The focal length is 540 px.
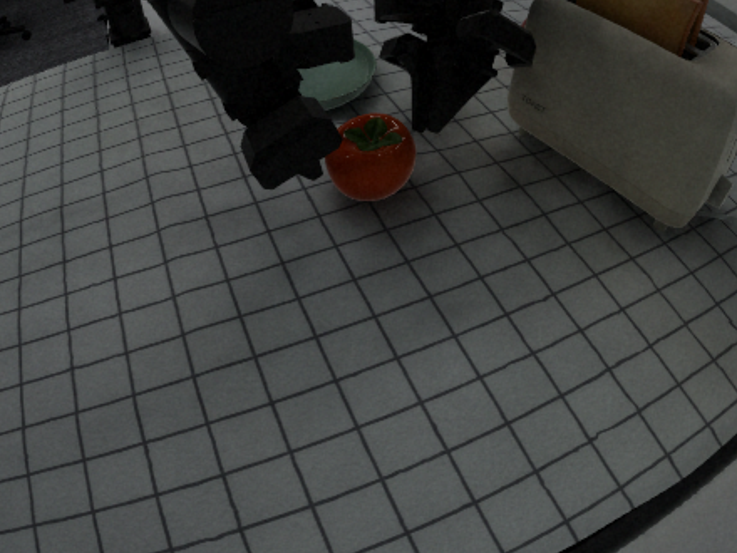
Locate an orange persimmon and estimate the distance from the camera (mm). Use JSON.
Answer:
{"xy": [374, 155], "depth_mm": 443}

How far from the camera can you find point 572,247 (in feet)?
1.504

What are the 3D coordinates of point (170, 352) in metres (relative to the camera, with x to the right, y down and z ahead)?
(-0.148, 0.058, 0.386)

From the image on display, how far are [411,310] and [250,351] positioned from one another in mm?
124

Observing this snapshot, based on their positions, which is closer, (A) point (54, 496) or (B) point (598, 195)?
(A) point (54, 496)

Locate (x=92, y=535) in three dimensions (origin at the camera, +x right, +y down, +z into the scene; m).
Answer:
(-0.175, 0.171, 0.295)

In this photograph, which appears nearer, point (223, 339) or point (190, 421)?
point (190, 421)

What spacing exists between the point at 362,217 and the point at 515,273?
141 millimetres

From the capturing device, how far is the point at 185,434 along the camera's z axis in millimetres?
346

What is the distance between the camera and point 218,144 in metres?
0.541

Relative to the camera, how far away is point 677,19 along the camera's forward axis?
0.362m

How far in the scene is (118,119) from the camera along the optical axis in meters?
0.575

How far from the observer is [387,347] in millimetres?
393

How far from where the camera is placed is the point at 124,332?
1.297 ft

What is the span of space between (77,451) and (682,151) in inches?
20.49

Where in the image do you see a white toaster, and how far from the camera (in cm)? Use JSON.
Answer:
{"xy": [600, 111], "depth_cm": 44.1}

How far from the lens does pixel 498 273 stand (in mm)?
438

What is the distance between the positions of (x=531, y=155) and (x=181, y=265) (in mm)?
360

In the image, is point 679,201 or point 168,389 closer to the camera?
point 168,389
